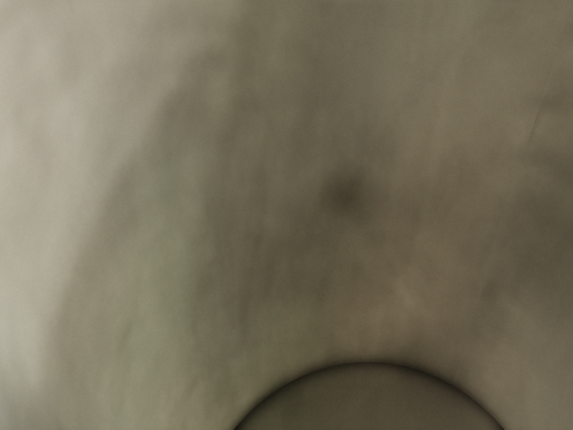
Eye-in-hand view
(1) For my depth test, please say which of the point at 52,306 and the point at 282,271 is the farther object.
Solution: point at 282,271
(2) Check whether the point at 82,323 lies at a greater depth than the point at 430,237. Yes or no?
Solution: No
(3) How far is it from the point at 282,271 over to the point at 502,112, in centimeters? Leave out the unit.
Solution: 4.1
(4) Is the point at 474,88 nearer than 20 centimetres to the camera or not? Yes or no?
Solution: Yes
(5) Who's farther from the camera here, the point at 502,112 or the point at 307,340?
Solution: point at 307,340
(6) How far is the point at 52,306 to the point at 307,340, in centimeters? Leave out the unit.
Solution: 6.4
